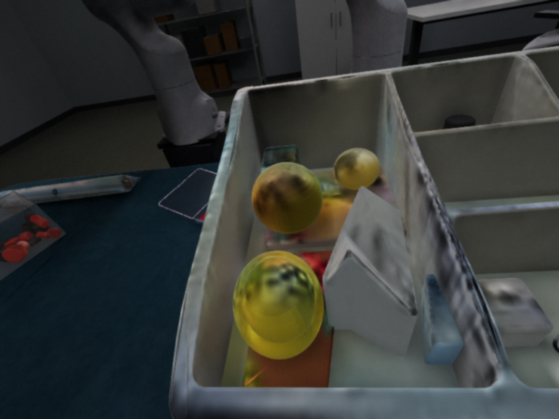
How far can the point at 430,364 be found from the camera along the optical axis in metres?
0.09

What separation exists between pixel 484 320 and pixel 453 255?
0.02 m

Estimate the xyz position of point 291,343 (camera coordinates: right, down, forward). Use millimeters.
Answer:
(4, 39, 79)

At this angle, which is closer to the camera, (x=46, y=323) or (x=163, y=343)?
(x=163, y=343)

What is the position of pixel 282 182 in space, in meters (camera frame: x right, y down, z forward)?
(0.001, -0.012, 0.114)

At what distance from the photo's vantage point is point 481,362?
0.230 feet

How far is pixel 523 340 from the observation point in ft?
0.28

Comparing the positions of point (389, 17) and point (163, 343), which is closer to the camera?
point (163, 343)

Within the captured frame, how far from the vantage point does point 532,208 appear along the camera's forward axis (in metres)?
0.09

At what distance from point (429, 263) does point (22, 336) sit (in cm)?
47.2

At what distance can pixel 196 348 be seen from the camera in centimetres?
7.8

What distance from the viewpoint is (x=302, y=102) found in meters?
0.16

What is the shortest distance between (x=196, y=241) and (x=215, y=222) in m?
0.35

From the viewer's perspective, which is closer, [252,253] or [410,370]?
[410,370]

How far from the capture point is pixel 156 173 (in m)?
0.63

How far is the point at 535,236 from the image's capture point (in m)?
0.09

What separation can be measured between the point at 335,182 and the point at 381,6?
0.54 metres
